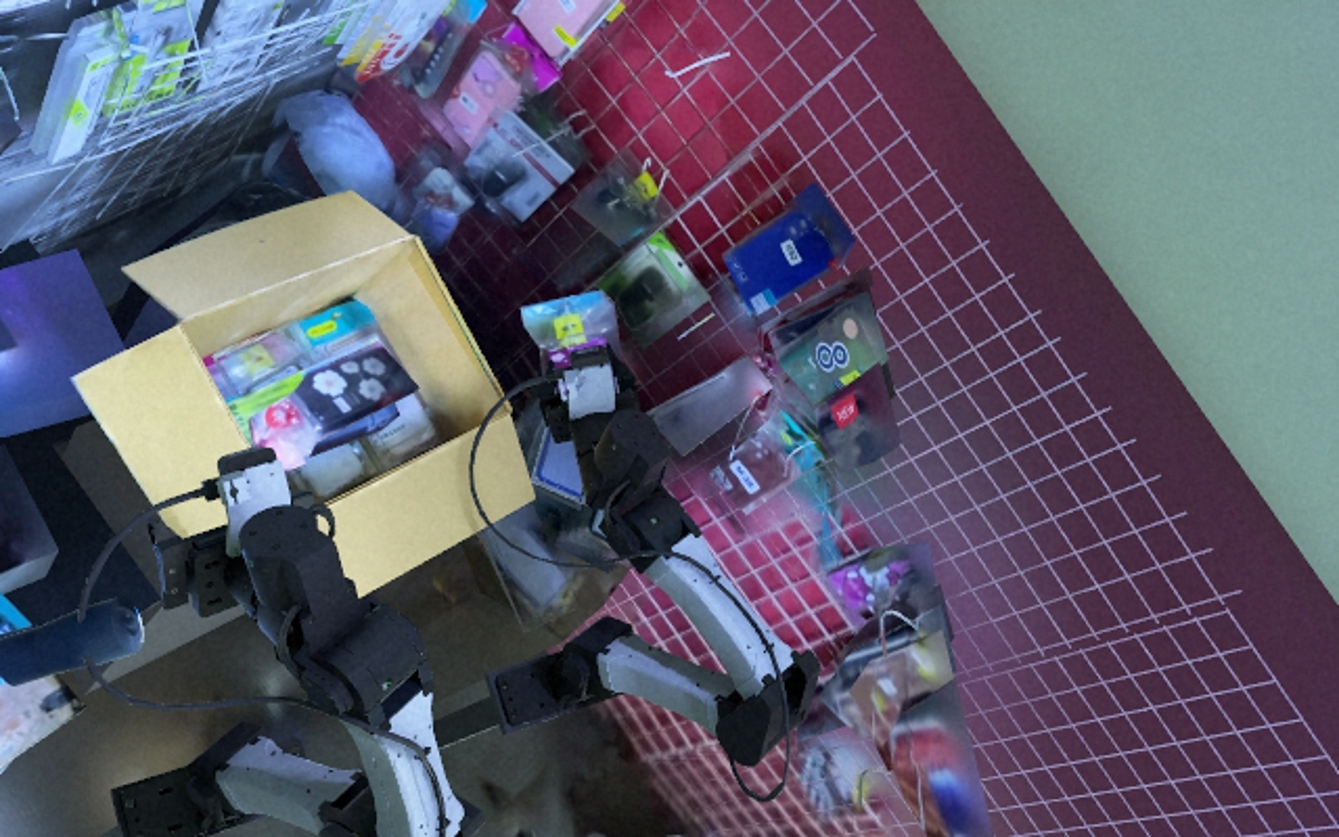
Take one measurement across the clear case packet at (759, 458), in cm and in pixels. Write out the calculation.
True span ≈ 8.4 cm
Opposite edges: (744, 441), (784, 487)
Apparent span = √((784 − 744)² + (487 − 441)²) = 61 px
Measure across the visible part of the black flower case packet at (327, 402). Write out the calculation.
True span ≈ 7.9 cm
Opposite edges: (308, 372), (344, 428)
Apparent span = √((344 − 308)² + (428 − 372)²) = 67 px
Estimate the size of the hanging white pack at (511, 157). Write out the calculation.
True span ≈ 12.2 cm
Opposite edges: (486, 132), (549, 195)
Apparent span = √((549 − 486)² + (195 − 132)²) = 89 px
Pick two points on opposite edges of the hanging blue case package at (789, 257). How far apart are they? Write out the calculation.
True span ≈ 9.7 cm
Opposite edges: (764, 220), (809, 286)
Apparent span = √((809 − 764)² + (286 − 220)²) = 80 px
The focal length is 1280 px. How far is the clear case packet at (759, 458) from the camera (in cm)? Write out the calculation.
Depth = focal length × true span / apparent span = 1280 × 8.4 / 61 = 176.3 cm
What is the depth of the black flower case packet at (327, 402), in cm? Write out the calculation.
Depth = focal length × true span / apparent span = 1280 × 7.9 / 67 = 150.9 cm
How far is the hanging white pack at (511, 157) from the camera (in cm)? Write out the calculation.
Depth = focal length × true span / apparent span = 1280 × 12.2 / 89 = 175.5 cm
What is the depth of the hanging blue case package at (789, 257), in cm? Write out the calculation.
Depth = focal length × true span / apparent span = 1280 × 9.7 / 80 = 155.2 cm
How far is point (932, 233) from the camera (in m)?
1.519
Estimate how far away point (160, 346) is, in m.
1.286
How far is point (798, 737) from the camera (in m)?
2.127
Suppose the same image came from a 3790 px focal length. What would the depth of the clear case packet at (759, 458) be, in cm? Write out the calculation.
Depth = focal length × true span / apparent span = 3790 × 8.4 / 61 = 521.9 cm
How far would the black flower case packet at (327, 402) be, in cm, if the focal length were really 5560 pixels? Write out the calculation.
Depth = focal length × true span / apparent span = 5560 × 7.9 / 67 = 655.6 cm
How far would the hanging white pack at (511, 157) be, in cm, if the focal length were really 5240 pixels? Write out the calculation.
Depth = focal length × true span / apparent span = 5240 × 12.2 / 89 = 718.3 cm
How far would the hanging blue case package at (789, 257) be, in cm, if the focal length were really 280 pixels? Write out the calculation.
Depth = focal length × true span / apparent span = 280 × 9.7 / 80 = 34.0 cm
